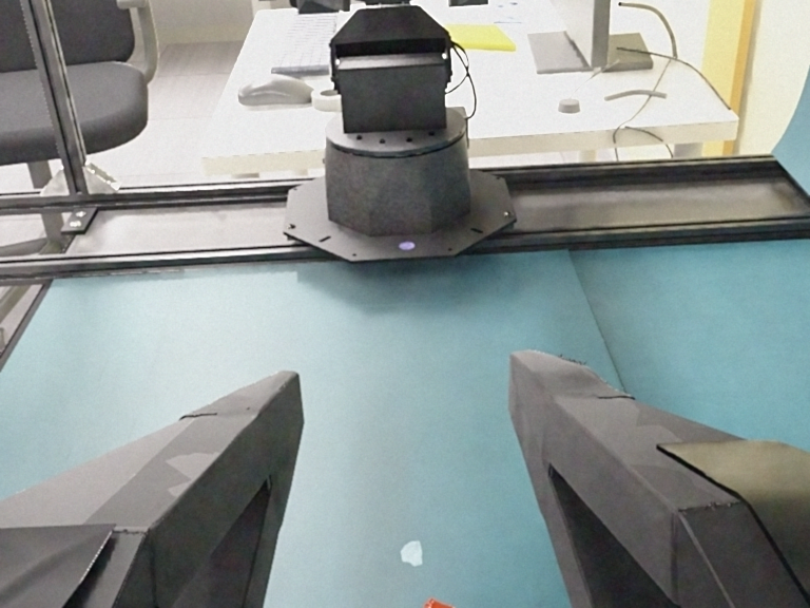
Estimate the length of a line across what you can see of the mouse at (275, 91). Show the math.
Physical size ≈ 4.5 cm
Opposite edges: (275, 73), (275, 105)
Apparent size = 105 − 73 = 32 px
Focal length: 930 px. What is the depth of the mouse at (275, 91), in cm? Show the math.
Depth = focal length × physical size ÷ apparent size = 930 × 4.5 ÷ 32 = 130.8 cm
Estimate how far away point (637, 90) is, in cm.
122.2
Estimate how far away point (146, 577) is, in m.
0.092
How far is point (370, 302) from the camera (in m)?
0.770
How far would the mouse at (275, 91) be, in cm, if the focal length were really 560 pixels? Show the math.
Depth = focal length × physical size ÷ apparent size = 560 × 4.5 ÷ 32 = 78.8 cm
